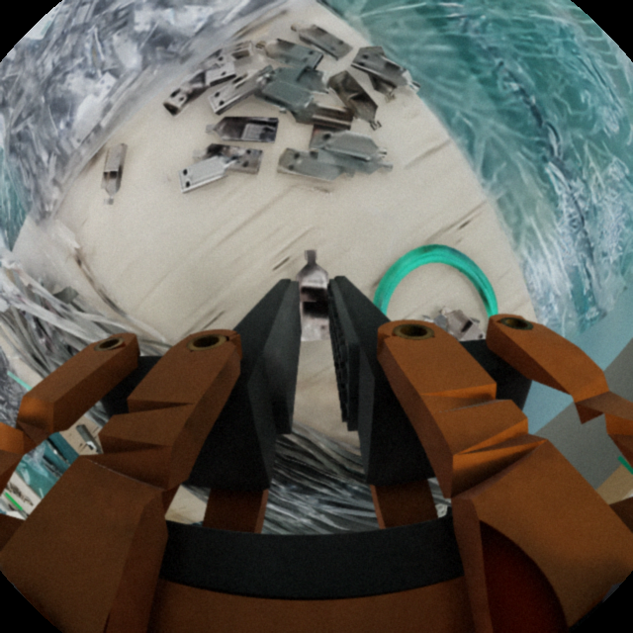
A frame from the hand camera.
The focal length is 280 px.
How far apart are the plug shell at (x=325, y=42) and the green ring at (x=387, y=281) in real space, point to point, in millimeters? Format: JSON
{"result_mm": 130}
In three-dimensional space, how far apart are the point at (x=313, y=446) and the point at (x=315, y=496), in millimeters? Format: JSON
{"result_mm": 40}
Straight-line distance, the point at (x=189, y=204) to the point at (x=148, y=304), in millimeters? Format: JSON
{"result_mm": 61}
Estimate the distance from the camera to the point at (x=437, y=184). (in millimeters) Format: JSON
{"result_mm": 121}
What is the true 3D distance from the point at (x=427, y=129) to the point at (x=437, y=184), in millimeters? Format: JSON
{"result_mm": 30}
